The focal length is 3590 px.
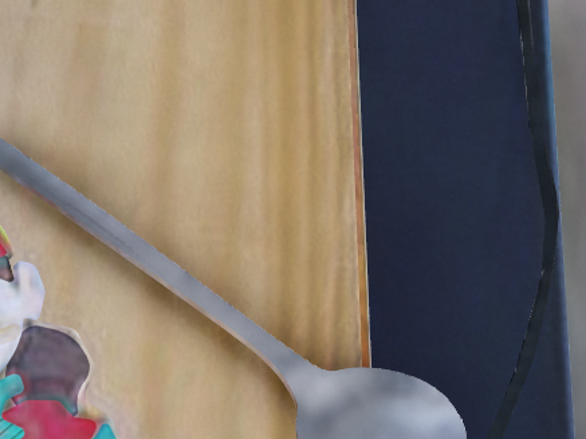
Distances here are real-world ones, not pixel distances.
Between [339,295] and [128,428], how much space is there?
66 mm

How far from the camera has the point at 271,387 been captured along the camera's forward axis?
0.924 meters

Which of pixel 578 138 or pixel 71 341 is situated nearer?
pixel 71 341

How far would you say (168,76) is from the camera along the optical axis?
973mm

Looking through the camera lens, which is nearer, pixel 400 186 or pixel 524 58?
pixel 524 58

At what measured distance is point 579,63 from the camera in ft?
6.805

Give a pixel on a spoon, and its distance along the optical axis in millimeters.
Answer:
[341,431], 914 millimeters

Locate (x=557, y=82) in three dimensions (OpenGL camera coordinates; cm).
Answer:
(15.2, 7.9, -206.9)

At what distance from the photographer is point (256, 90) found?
969mm

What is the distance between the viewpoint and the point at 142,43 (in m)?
0.979

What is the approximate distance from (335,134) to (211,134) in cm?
3.3

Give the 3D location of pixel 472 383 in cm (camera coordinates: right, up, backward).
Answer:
(7.6, -6.9, -152.2)

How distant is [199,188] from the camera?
95.5 cm

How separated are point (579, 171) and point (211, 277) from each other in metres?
1.113

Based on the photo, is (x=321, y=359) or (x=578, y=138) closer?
(x=321, y=359)

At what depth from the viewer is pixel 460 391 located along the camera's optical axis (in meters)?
1.520

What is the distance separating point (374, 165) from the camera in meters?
1.579

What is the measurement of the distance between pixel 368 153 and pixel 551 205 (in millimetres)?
379
